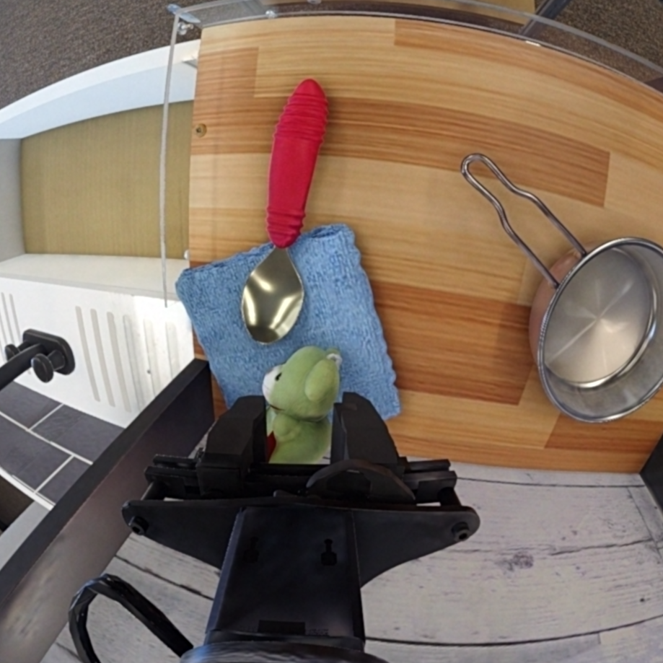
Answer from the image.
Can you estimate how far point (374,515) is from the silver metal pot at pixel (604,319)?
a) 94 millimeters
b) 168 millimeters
b
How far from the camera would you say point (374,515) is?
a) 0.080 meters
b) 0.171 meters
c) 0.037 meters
a
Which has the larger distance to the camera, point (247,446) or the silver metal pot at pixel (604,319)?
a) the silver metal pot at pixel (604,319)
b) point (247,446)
a
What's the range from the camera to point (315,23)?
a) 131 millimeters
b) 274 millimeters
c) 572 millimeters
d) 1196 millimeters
a
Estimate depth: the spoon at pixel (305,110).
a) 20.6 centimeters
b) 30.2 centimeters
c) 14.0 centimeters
c
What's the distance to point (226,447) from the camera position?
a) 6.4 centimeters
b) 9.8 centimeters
b
